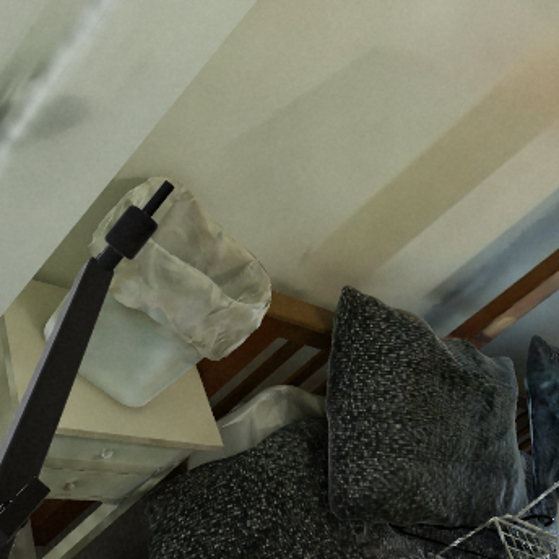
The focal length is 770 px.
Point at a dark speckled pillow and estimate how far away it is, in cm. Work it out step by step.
Pixel: (428, 392)
Edge pixels: (426, 322), (426, 523)
Size in the image = 523 − 322 = 201 px
Physical size ≈ 37.5 cm
Distance from the camera = focal length × physical size / size in the image = 770 × 37.5 / 201 = 143.7 cm
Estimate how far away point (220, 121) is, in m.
1.210
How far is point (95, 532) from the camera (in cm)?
152.4
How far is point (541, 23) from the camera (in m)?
1.265
